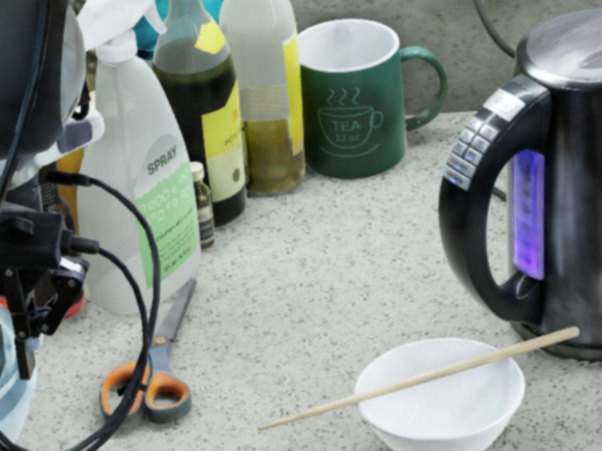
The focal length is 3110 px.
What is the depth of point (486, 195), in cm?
231.8
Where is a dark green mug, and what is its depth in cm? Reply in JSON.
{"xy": [372, 113], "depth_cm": 263.3}
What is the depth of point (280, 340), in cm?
248.9
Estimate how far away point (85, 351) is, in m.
2.510
